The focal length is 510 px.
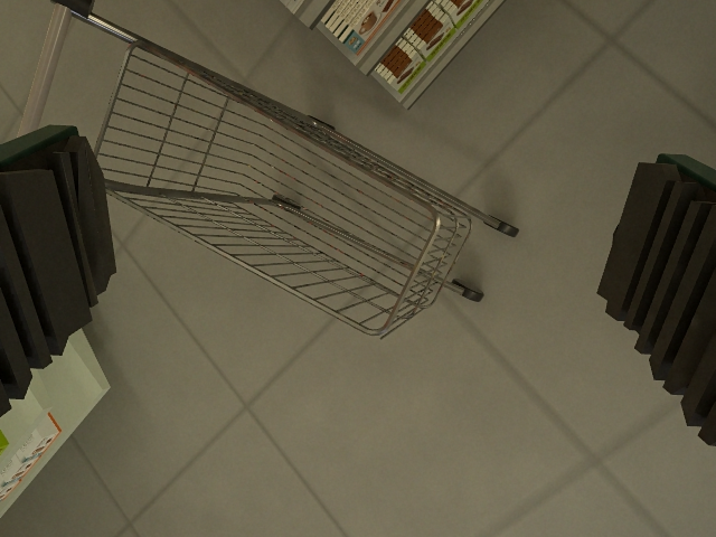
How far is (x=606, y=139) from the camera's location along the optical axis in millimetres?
1344

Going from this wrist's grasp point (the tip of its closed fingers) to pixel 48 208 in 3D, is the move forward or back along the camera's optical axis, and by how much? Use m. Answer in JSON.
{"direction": "back", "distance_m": 0.018}

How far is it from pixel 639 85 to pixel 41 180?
1.534 m

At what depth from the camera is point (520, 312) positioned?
57.09 inches

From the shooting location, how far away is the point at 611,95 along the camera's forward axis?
133.4 centimetres

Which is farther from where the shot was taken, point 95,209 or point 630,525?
point 630,525

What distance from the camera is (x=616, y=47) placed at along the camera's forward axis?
4.340 ft

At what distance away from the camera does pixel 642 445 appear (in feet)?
4.443

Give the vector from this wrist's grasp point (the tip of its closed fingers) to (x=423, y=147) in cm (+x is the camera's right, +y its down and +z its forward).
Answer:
(19.6, -35.7, 144.6)

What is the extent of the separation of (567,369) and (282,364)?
910 millimetres

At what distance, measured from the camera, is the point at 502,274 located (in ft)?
4.797

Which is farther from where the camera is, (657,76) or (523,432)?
(523,432)

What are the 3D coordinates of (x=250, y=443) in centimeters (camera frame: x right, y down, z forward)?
(-38.7, 62.7, 182.0)

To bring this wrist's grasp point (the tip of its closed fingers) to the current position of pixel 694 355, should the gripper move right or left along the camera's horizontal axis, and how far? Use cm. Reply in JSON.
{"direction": "right", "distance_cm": 3.9}

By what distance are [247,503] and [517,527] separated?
0.939 meters

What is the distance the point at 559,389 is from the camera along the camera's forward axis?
1.423 m

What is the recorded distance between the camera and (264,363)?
1778 mm

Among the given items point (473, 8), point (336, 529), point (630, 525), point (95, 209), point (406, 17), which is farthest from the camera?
point (336, 529)

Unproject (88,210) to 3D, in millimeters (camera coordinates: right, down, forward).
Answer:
(-39, -8, 73)

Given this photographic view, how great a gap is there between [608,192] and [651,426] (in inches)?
24.78

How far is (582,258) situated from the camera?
4.536 feet

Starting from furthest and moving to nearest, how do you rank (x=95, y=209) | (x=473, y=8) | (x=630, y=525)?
(x=630, y=525)
(x=473, y=8)
(x=95, y=209)

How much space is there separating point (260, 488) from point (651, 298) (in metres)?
1.950

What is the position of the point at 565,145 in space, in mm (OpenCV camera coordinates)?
(564, -333, 1382)

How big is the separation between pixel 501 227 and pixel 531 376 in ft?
1.445

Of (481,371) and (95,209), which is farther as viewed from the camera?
(481,371)

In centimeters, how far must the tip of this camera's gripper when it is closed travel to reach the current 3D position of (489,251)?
144.4
